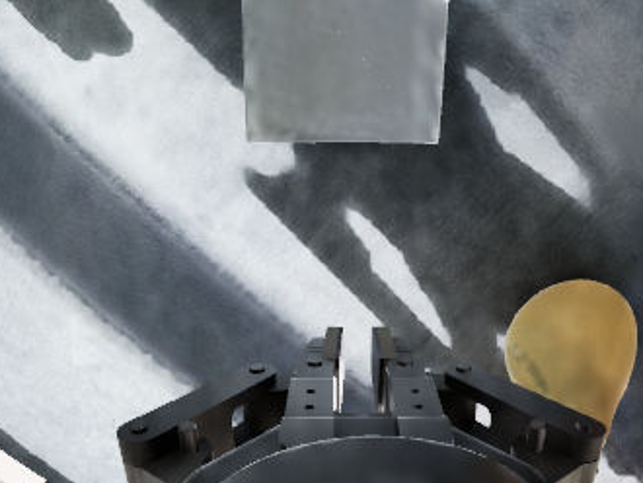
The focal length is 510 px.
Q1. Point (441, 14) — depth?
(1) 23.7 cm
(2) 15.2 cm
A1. 2

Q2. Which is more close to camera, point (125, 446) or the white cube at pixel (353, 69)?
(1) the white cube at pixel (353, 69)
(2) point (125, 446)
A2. 2

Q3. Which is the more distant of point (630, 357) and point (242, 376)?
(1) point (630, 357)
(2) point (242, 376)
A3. 1

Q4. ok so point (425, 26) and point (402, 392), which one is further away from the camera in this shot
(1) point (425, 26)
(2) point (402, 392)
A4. 1

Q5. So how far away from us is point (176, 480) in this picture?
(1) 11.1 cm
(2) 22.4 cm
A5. 1

